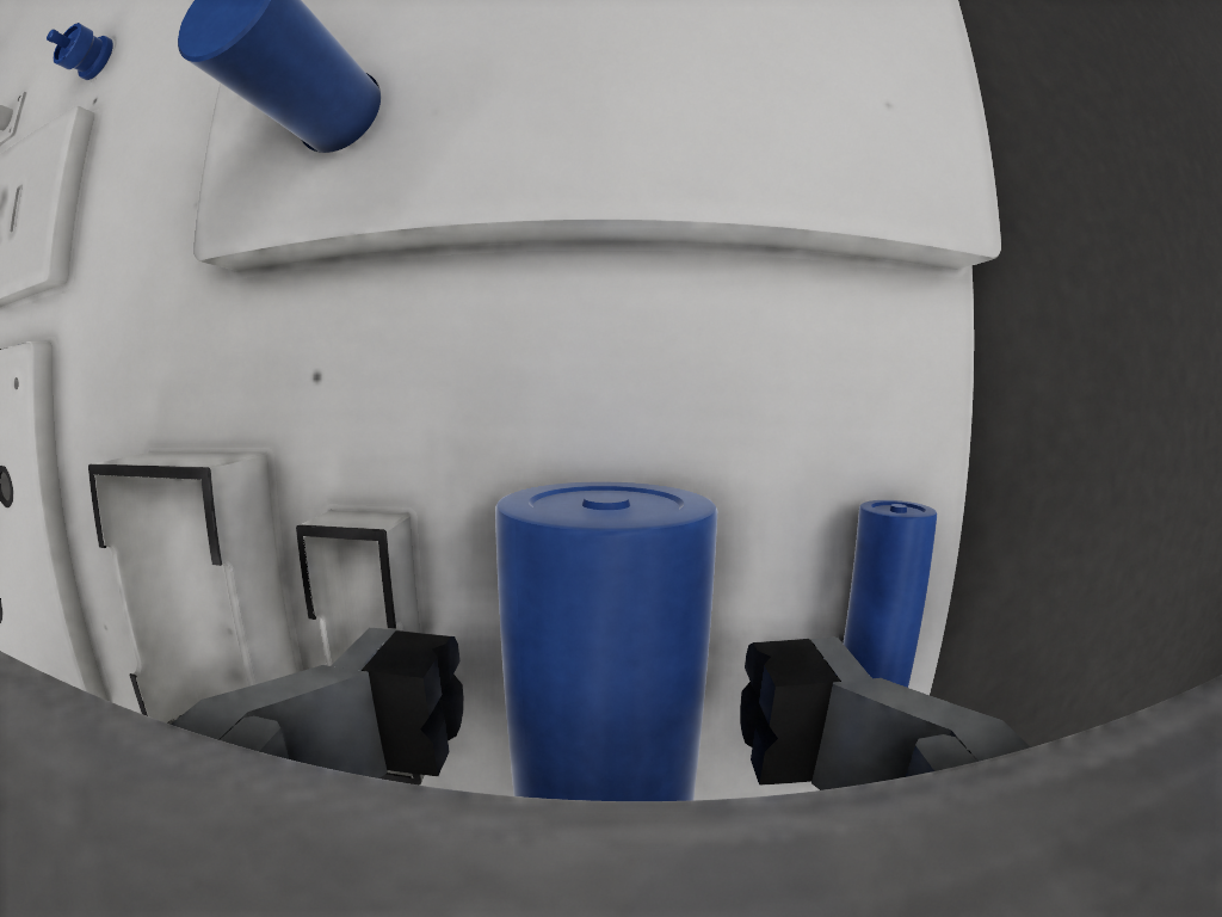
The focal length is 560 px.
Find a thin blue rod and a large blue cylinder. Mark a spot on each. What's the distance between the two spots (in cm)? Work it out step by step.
Thin blue rod: at (889, 586), depth: about 8.8 cm
Large blue cylinder: at (625, 733), depth: about 7.2 cm
Gap in the image plane: about 4.9 cm
Depth gap = 8.8 - 7.2 = 1.6 cm
Straight-line distance = sqrt(gap in the image plane^2 + depth gap^2) = sqrt(4.9^2 + 1.6^2) = 5.2 cm
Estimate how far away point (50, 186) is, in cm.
8.3
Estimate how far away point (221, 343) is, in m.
0.098
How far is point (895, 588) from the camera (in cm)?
8.7
